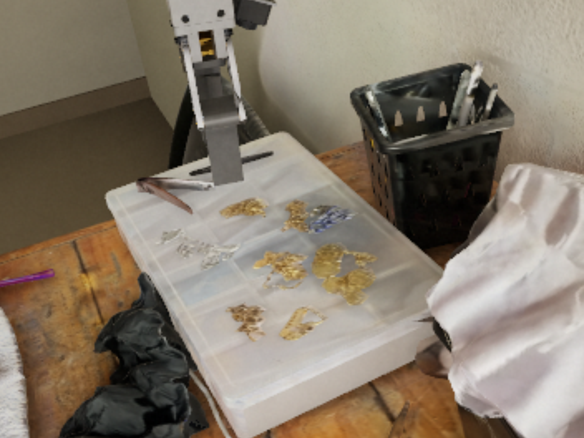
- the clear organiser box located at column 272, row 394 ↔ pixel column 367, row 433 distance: 3 inches
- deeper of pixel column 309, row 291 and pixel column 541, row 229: pixel column 309, row 291
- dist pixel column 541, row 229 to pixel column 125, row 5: 90 inches
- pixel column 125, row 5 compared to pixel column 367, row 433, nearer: pixel column 367, row 433
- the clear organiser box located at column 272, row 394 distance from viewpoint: 19 inches
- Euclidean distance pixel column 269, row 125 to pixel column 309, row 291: 33 inches
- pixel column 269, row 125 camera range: 53 inches
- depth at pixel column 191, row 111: 52 inches
